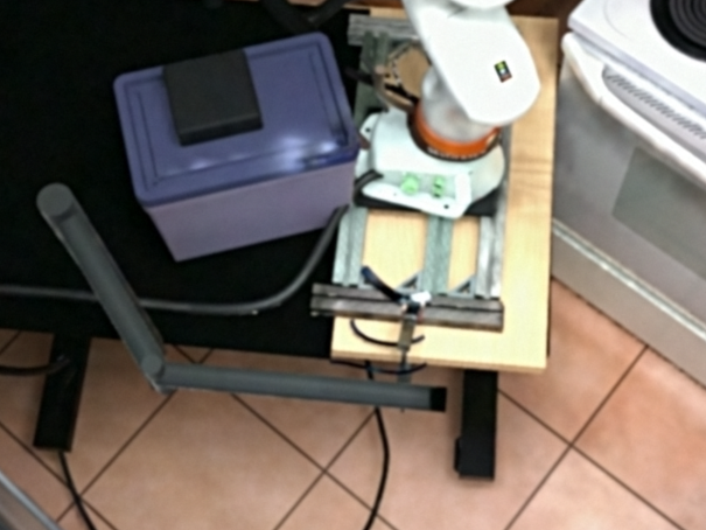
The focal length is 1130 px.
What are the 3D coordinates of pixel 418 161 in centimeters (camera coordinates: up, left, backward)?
(14.7, -9.3, -161.0)

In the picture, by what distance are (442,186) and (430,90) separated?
7.94 inches

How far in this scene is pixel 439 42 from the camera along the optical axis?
1.360 metres

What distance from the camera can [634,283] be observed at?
2208 mm

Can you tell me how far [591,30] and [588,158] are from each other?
1.080ft

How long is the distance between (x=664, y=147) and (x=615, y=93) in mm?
133

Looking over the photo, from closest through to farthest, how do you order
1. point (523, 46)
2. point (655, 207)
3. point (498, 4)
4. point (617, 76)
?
1. point (498, 4)
2. point (523, 46)
3. point (617, 76)
4. point (655, 207)

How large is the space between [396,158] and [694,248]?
23.52 inches

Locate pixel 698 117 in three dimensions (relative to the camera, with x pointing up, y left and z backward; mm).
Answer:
(212, -496, -1622)

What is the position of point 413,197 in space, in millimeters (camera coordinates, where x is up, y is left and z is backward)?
(99, -90, -1675)

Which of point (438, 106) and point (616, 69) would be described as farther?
point (616, 69)

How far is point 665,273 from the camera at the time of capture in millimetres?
2047

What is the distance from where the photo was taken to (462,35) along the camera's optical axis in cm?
134.0

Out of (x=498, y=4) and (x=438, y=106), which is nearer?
(x=498, y=4)

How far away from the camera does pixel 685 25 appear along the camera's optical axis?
161.9cm

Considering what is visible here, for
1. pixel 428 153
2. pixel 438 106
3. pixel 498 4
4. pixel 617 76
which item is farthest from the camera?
pixel 617 76

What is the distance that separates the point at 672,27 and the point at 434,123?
1.323 feet

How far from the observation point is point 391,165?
1.633 metres

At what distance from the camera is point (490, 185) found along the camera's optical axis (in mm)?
1671

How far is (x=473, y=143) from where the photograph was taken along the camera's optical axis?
1.531 meters

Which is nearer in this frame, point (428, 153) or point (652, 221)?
point (428, 153)

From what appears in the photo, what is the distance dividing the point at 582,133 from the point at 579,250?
420 millimetres

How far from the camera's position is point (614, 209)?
6.546 ft
